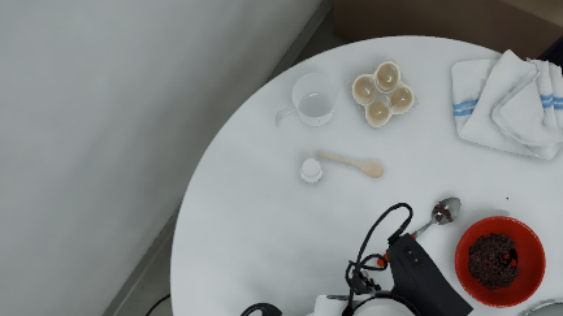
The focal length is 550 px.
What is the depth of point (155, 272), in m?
1.772
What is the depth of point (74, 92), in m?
0.861
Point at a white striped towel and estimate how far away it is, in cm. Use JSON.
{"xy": [519, 125], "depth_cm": 101.9}
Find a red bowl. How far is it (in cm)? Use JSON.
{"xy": [527, 252], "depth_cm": 100.9}
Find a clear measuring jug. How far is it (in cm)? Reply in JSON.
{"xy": [319, 94], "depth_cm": 104.4}
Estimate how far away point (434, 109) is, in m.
1.048
